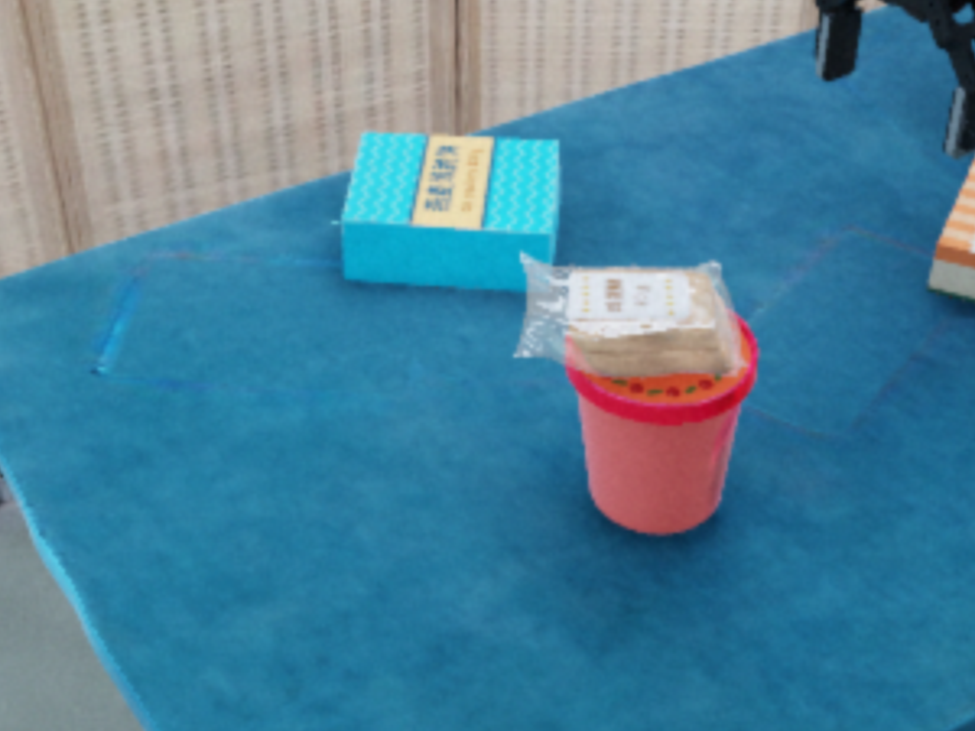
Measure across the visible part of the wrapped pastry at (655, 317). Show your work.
Physical size ≈ 12.7 cm
Opposite edges: (527, 313), (737, 321)
Size in the image = √((737 − 527)² + (321 − 313)²) = 210 px
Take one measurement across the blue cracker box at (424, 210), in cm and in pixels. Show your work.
Physical size ≈ 15.9 cm
Opposite edges: (344, 206), (558, 217)
Size in the image = √((558 − 344)² + (217 − 206)²) = 214 px
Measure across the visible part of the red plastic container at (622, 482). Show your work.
Physical size ≈ 8.5 cm
Opposite edges: (589, 461), (727, 470)
Size in the image = √((727 − 589)² + (470 − 461)²) = 138 px
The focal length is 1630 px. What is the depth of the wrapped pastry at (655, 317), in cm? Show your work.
Distance from the camera = focal length × physical size ÷ size in the image = 1630 × 12.7 ÷ 210 = 98.6 cm
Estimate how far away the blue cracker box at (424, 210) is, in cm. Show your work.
Distance from the camera = focal length × physical size ÷ size in the image = 1630 × 15.9 ÷ 214 = 121.1 cm
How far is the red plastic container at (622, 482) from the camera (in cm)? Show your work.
Distance from the camera = focal length × physical size ÷ size in the image = 1630 × 8.5 ÷ 138 = 100.4 cm
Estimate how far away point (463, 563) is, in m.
0.996
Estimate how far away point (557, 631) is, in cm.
95.2
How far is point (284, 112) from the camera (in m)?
2.021
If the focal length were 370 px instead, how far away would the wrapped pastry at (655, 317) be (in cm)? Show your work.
Distance from the camera = focal length × physical size ÷ size in the image = 370 × 12.7 ÷ 210 = 22.4 cm
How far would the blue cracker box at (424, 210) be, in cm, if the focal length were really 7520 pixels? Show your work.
Distance from the camera = focal length × physical size ÷ size in the image = 7520 × 15.9 ÷ 214 = 558.7 cm
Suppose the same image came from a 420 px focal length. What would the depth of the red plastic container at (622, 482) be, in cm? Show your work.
Distance from the camera = focal length × physical size ÷ size in the image = 420 × 8.5 ÷ 138 = 25.9 cm
